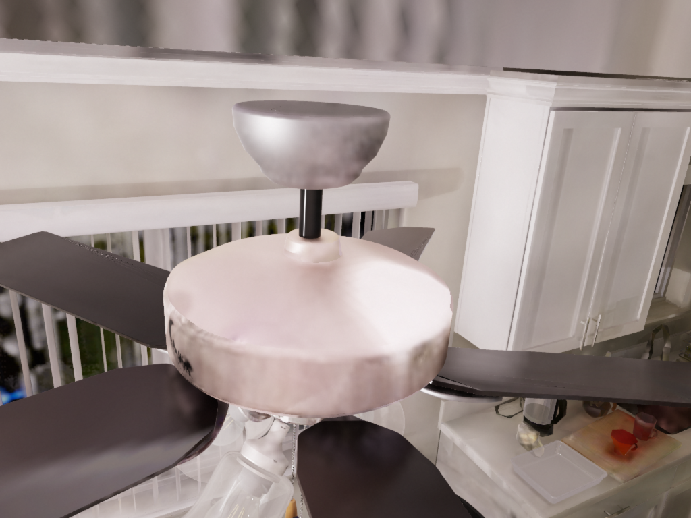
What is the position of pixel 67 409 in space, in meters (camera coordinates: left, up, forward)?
(0.244, -0.132, 0.490)

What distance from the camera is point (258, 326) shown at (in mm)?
458

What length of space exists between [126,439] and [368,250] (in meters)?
0.296

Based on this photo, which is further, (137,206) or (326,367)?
(137,206)

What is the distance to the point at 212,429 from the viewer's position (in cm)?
49.4

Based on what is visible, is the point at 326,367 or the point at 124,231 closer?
the point at 326,367

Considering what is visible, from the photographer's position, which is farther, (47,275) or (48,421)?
(47,275)

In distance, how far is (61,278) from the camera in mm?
814

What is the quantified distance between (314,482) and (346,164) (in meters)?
0.258

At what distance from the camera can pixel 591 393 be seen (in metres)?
0.571

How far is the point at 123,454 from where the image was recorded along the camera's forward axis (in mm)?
460

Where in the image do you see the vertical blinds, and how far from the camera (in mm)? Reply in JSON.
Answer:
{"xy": [57, 216], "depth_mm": 1490}

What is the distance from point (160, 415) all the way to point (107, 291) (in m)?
0.329

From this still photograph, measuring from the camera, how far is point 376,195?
1944 millimetres

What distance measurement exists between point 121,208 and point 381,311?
1273 millimetres

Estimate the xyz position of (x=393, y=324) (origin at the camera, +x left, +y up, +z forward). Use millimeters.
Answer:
(-41, -56, 480)

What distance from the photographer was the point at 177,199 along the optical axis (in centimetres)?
162.9

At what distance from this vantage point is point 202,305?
0.491m

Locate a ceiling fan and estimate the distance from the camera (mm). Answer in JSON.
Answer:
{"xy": [250, 323], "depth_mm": 461}
